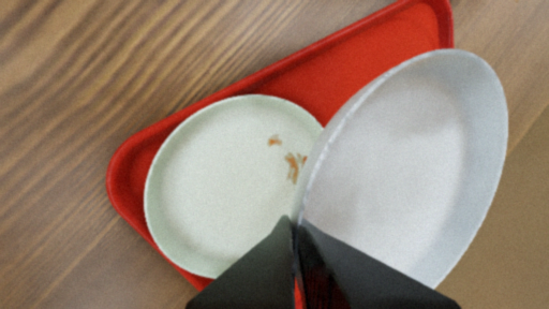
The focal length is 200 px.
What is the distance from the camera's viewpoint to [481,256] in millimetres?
375

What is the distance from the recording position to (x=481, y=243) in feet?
1.26

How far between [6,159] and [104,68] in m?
0.09

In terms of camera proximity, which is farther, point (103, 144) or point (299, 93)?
point (299, 93)

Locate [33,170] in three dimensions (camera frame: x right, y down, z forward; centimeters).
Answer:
(-17.2, 1.1, 14.4)

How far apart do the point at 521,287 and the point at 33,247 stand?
627mm

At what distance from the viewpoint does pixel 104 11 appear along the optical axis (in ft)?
0.45

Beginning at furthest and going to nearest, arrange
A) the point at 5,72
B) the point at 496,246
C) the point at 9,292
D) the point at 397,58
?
1. the point at 496,246
2. the point at 397,58
3. the point at 9,292
4. the point at 5,72

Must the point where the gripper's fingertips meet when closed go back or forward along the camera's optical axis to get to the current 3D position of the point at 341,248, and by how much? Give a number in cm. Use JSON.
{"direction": "back", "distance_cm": 5.0}

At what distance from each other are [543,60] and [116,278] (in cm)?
75.6

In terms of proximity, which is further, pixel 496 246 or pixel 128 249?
pixel 496 246

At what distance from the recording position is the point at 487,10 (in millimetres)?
288

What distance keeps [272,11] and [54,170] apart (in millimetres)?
214

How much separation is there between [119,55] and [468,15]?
16.40 inches

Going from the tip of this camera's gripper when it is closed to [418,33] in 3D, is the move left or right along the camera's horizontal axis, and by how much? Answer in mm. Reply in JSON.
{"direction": "right", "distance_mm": 166}

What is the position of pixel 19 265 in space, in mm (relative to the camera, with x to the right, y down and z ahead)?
(-196, 86, 155)

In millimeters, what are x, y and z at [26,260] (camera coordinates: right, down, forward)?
(-192, 82, 156)

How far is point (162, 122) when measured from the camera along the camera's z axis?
0.494 ft

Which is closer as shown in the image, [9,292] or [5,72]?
[5,72]

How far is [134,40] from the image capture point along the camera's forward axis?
14.7 centimetres

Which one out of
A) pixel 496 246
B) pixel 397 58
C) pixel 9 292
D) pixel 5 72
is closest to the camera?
pixel 5 72

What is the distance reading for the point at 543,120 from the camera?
0.44 meters

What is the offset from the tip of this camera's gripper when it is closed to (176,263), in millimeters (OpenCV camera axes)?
(-95, 55, 63)

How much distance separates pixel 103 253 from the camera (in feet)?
0.58

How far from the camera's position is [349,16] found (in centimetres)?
20.8

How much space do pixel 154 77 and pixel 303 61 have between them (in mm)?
129

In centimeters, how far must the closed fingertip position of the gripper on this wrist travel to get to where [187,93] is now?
13.5
